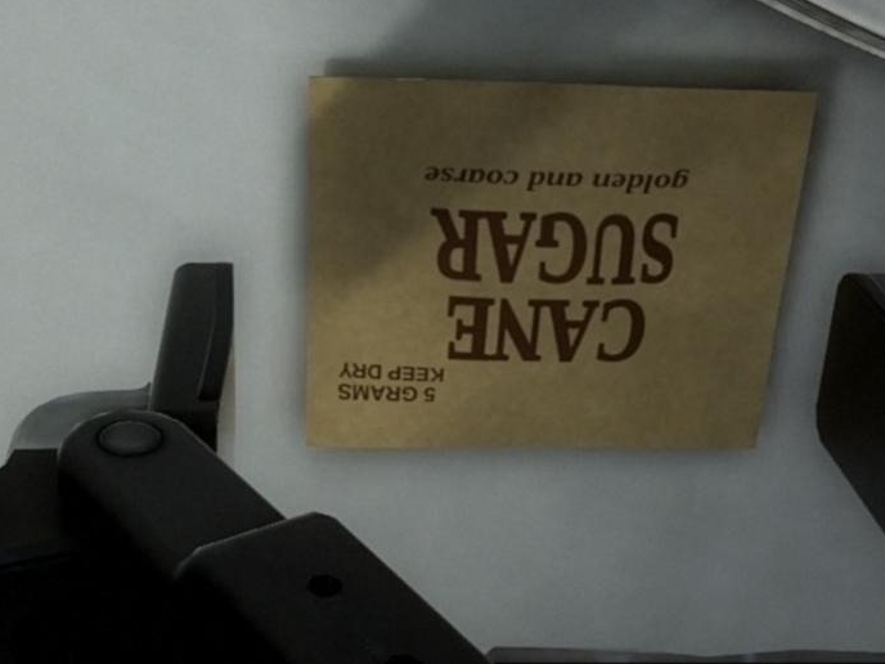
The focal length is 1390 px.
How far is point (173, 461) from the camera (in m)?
0.112
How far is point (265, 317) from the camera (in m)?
0.181
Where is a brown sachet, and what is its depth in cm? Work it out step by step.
Position in the image: (421, 277)
Endpoints: (308, 261), (784, 274)
Apparent size = √((784 − 308)² + (274 − 261)²) = 476 px
Real size ≈ 6.0 cm
Distance from the camera = focal length × real size / apparent size = 1390 × 6.0 / 476 = 17.5 cm
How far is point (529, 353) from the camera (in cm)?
17.7
